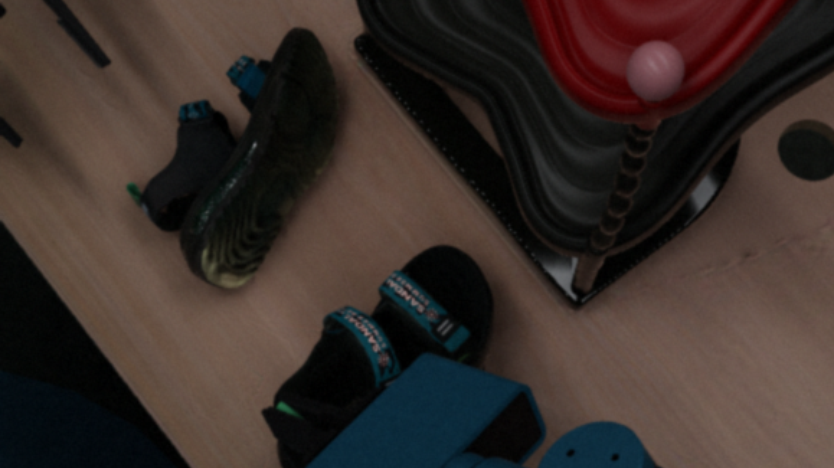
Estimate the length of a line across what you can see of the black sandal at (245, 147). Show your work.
Real size ≈ 17.7 cm
Opposite edges: (180, 245), (318, 40)
Size in the image = √((318 − 180)² + (245 − 40)²) = 247 px
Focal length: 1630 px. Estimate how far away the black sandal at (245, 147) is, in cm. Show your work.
Depth = focal length × real size / size in the image = 1630 × 17.7 / 247 = 116.8 cm
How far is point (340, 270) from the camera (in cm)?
117.4
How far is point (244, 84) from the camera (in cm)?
114.2
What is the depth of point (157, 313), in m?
1.160
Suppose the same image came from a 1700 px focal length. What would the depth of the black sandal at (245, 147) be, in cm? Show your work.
Depth = focal length × real size / size in the image = 1700 × 17.7 / 247 = 121.8 cm
